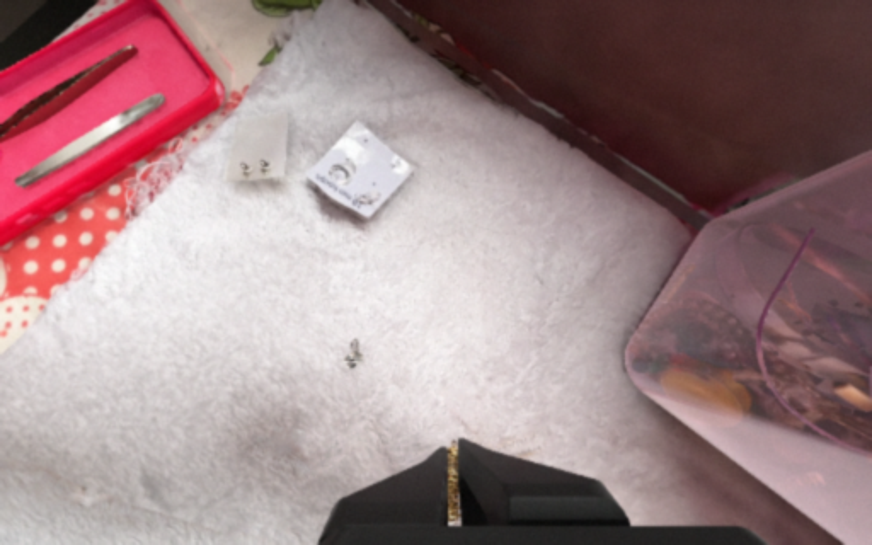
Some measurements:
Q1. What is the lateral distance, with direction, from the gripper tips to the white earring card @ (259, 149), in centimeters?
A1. 9.7 centimeters to the left

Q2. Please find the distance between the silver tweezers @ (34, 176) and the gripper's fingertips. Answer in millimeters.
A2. 248 millimeters

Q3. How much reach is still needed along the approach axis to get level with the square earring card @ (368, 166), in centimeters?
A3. 4.3 centimeters

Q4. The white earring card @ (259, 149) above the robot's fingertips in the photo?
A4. Yes

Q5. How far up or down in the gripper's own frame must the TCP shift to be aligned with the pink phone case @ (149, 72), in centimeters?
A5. 18.6 centimeters up

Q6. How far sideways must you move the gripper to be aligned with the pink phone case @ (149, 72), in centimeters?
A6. 16.8 centimeters to the left

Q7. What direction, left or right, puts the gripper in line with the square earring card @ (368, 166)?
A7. Left

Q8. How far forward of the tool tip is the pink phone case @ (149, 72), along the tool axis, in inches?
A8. 2.1 inches

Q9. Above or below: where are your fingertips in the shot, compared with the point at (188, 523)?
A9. Above

